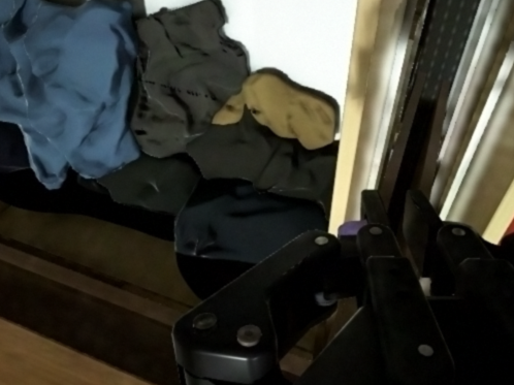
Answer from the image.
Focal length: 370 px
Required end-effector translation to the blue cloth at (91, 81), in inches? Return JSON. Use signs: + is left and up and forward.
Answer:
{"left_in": 10.6, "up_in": 1.1, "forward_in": 9.5}
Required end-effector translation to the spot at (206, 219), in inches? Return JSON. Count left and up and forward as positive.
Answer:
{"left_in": 6.1, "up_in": -4.6, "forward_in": 8.5}
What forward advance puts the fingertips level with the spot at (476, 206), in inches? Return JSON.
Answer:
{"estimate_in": 5.3}
